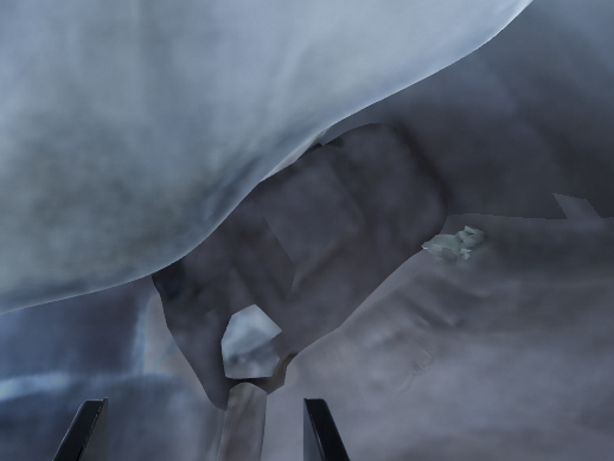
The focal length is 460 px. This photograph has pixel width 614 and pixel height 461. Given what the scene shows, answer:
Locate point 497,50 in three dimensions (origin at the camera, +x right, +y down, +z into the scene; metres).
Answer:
(0.115, -0.122, 0.310)

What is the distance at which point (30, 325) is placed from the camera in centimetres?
19.8

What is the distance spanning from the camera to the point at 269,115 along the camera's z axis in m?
0.107

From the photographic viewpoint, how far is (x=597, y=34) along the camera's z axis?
0.753 ft

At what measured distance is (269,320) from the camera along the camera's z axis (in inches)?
12.44

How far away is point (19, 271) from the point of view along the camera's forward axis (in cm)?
10.2

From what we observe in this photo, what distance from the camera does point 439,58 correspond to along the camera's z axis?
120 mm

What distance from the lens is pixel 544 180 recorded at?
0.365 metres

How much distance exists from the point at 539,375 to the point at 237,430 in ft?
0.530

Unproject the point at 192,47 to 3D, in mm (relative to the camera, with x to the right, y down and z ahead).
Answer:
(-26, -40, 90)

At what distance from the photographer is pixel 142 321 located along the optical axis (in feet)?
1.080

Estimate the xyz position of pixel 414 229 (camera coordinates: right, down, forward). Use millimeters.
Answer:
(92, -11, 488)

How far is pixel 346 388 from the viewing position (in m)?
0.375
